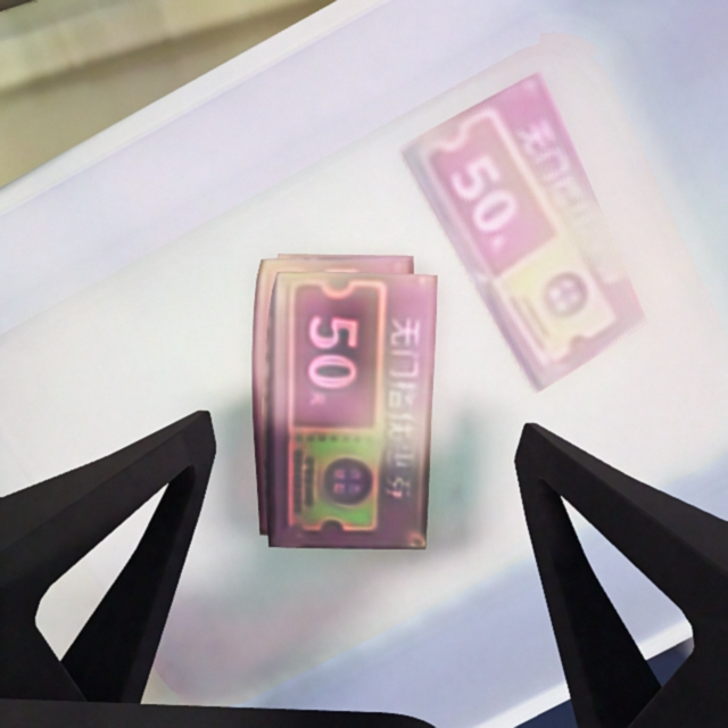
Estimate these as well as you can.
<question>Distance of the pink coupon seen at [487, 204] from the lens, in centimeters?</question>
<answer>19.4 cm.</answer>
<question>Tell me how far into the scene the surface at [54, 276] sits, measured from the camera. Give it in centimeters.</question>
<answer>18.0 cm.</answer>
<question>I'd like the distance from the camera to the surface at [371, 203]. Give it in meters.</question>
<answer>0.194 m.</answer>
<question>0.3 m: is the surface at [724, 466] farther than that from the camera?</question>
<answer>No.</answer>
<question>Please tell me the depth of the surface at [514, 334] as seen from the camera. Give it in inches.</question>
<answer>7.9 in.</answer>
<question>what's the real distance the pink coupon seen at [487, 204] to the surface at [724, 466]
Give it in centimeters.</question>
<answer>17.0 cm.</answer>
